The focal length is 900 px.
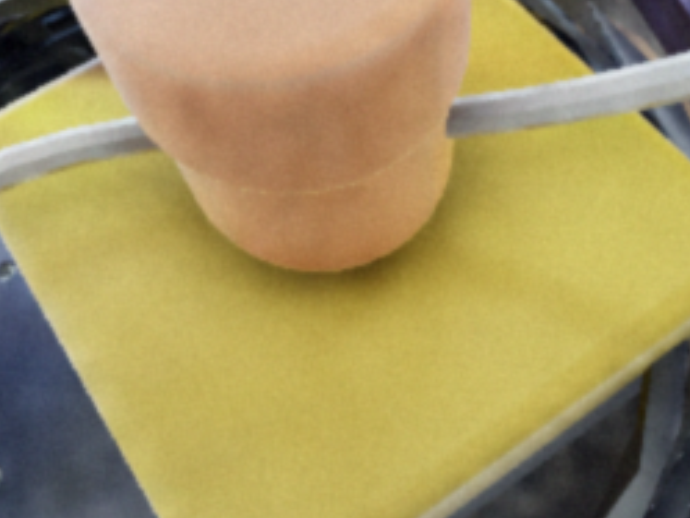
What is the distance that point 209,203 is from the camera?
97 mm

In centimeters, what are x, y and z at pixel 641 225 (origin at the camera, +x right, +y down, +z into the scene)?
(3.5, -0.4, 10.6)

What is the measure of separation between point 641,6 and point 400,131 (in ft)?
0.412

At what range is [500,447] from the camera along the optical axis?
0.097m

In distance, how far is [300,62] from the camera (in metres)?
0.068

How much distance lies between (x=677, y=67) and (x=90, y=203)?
2.79 inches

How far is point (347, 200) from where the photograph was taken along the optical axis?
88 millimetres

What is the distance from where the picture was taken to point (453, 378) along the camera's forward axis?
9.9 cm

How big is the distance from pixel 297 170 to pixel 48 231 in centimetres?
4.7

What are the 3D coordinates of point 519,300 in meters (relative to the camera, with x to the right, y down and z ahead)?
(0.020, 0.005, 0.103)

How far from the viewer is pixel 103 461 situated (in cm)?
15.6

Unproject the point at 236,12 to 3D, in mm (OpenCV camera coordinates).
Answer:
(-8, -19, 69)

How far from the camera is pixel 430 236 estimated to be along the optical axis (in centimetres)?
10.8

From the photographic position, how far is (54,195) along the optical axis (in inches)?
4.51

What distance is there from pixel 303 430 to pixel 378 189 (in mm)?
28

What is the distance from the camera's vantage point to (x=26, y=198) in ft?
0.376

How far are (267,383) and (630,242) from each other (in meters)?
0.045
